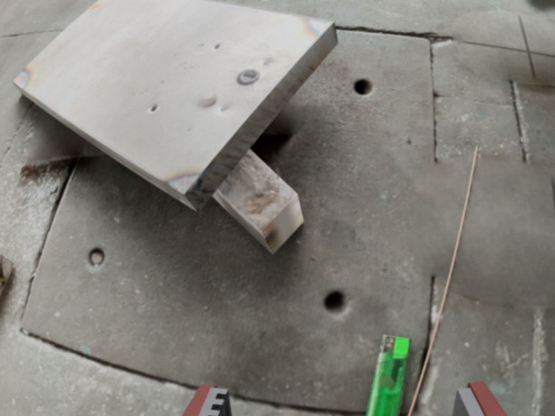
How far is the small support block at (255,186) from the grey metal slab at (144,103) in centimeters? Round it.

13 cm

How far is point (11,267) from point (116,64) in centimeters? Round it.

24 cm

How far is point (169,46) from point (285,66) in centimeters? Round it.

14 cm

How far is point (145,32) from point (229,132) in centimeters? Round it.

21 cm

How much distance separates the camera from the grey metal slab at (144,103) in centimeters? Round it.

35 cm

Point (299,34) is how far from the camera in centimeters? Round it.

34 cm

Estimate how far from the lens the small support block at (255,186) is. (Unit: centimeters) Round it.

31 cm

whats closer to the camera point (116,64) or point (285,66)

point (285,66)

